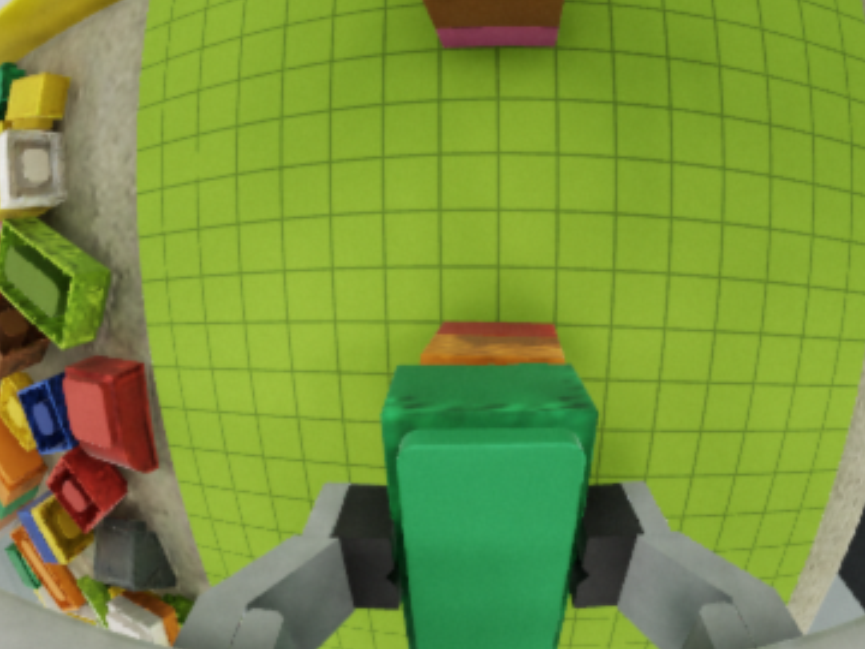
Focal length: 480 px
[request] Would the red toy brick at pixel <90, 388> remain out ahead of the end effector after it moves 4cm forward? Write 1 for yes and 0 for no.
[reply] 1
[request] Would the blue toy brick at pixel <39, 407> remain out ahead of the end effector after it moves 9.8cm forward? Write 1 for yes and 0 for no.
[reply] 0
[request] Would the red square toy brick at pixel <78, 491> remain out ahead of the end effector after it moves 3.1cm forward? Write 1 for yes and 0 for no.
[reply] 1
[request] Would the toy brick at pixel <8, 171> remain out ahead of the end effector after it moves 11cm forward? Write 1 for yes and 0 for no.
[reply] 0
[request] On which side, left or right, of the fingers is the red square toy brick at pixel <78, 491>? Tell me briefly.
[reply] My answer: left.
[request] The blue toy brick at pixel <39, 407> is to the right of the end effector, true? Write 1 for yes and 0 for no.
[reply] 0
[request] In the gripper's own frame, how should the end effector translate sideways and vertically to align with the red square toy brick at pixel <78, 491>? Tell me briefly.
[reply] You'd move 17.7cm to the left and 5.2cm down.
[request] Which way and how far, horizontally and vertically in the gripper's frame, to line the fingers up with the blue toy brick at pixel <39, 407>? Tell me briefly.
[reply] Go 19.0cm to the left and 1.3cm down.
